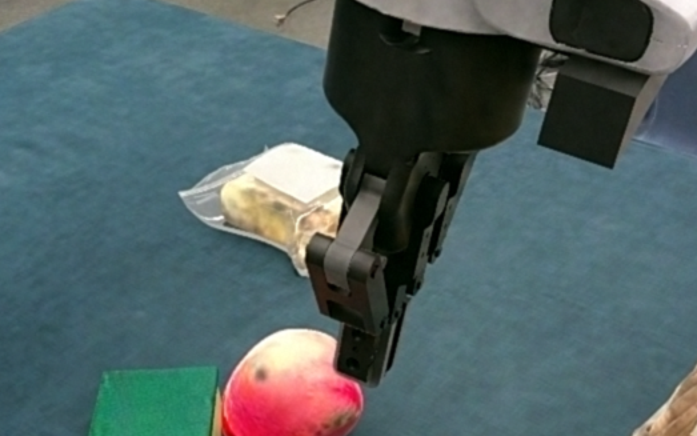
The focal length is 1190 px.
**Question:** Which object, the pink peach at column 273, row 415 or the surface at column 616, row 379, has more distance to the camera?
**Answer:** the surface at column 616, row 379

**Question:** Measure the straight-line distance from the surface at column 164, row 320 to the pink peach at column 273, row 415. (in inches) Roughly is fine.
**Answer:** 7 in

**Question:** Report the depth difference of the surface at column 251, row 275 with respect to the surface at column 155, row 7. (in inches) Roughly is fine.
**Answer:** -17 in

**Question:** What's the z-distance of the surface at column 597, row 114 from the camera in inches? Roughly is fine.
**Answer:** 15 in

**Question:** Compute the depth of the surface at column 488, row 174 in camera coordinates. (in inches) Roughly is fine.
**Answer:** 36 in

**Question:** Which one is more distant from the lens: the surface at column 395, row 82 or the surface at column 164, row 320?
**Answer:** the surface at column 164, row 320

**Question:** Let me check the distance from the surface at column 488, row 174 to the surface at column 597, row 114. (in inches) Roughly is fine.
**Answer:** 22 in

